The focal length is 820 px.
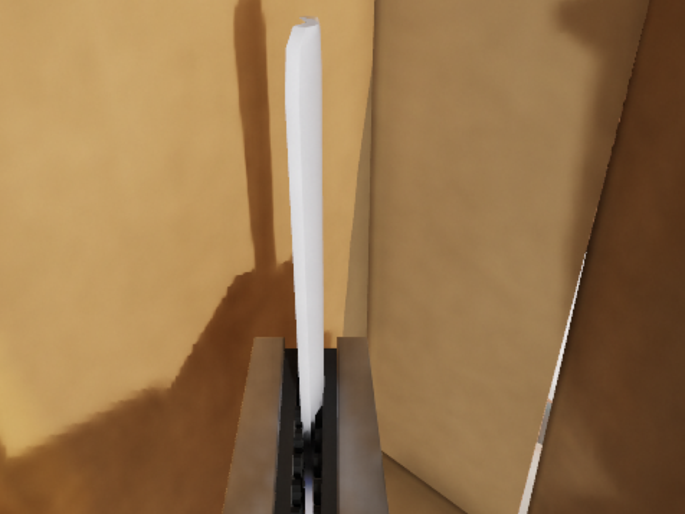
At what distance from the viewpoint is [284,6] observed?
123 mm

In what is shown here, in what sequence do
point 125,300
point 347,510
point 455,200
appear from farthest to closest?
point 455,200 > point 125,300 > point 347,510

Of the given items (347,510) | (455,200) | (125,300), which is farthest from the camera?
(455,200)

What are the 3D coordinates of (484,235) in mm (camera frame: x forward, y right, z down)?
(158, 27, -4)

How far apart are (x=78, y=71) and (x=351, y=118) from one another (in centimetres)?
6.3

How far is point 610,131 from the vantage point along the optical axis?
0.131 metres

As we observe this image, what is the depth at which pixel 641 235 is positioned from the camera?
134 mm

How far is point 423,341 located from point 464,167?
50 mm

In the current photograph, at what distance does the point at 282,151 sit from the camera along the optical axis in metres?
0.139

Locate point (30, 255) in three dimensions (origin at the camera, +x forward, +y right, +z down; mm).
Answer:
(105, -40, 0)

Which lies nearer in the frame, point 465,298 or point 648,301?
point 648,301

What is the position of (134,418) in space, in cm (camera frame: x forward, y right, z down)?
(13.7, -3.5, 2.7)

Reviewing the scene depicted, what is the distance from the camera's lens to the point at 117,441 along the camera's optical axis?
136 millimetres

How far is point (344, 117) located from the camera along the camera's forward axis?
0.490ft

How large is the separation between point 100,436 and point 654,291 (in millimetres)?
94

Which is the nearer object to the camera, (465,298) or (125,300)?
(125,300)

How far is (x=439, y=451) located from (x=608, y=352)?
67mm

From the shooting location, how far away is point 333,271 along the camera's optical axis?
171mm

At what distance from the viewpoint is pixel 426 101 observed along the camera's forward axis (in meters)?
0.147

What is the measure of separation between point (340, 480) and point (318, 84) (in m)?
0.050

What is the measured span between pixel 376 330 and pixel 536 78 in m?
0.081

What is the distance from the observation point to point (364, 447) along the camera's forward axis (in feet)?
0.349

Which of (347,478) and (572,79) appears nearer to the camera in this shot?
(347,478)
